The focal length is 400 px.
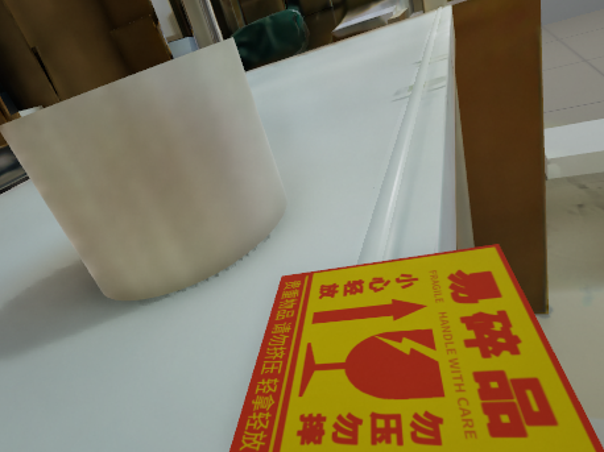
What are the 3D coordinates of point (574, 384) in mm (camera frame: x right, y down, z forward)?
(535, 315, 850)

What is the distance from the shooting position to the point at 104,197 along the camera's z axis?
97 millimetres

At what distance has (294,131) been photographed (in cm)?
23.3

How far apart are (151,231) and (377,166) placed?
0.09 meters

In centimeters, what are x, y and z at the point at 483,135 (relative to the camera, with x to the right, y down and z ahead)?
(35.7, -18.1, 84.4)

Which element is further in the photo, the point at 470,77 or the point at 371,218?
the point at 470,77

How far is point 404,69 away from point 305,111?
7.9cm

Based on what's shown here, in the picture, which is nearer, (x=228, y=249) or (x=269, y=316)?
(x=269, y=316)

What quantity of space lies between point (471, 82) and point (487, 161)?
0.17 m

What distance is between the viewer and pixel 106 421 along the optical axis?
0.08 meters

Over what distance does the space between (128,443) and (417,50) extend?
34.9cm

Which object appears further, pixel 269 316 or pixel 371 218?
pixel 371 218

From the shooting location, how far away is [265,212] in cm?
12.5

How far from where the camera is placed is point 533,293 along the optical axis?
100.0 cm

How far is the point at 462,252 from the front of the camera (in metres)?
0.09

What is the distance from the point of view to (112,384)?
85mm

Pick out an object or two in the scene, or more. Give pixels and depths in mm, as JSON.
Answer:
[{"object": "yellow warning sticker", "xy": [417, 360], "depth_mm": 68}]

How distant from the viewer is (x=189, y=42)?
70.9 cm
